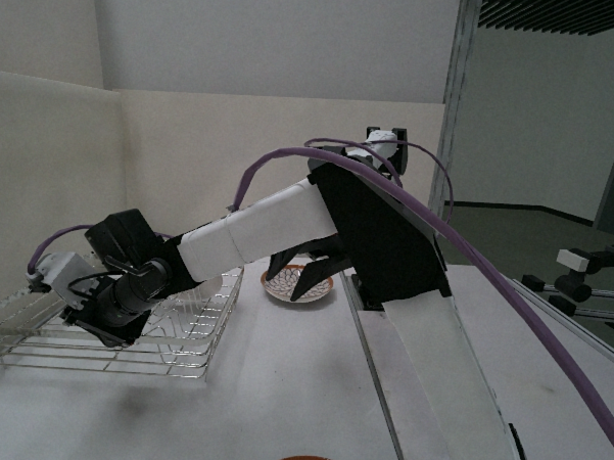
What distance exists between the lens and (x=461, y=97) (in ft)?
3.57

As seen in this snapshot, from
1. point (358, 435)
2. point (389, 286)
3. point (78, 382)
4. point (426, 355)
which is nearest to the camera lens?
point (389, 286)

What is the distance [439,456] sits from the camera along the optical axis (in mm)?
461

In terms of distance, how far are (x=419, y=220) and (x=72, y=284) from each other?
396mm

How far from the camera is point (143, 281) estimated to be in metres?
0.34

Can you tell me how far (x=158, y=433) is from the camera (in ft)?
1.54

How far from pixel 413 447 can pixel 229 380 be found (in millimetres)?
317

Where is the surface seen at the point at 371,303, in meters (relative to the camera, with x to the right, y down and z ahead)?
(0.171, 0.194, 0.847)

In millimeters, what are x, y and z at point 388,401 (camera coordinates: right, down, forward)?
(140, 293, 549)

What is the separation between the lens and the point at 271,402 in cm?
53.8

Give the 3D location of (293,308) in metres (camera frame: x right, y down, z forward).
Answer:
(-0.035, 0.203, 0.822)

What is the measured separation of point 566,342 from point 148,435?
2.895ft

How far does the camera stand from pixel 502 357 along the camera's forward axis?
683 millimetres

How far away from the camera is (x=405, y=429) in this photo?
1.635 feet

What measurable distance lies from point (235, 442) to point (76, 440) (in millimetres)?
226

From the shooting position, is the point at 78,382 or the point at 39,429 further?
the point at 78,382

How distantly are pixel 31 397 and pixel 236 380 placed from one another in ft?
1.08

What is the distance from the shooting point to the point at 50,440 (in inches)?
17.64

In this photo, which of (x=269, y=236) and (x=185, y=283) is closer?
(x=269, y=236)

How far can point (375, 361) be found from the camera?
2.111 feet

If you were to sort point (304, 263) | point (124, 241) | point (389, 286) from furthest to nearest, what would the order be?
1. point (304, 263)
2. point (124, 241)
3. point (389, 286)

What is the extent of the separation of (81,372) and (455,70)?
1.31 meters

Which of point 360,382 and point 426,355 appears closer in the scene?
point 426,355
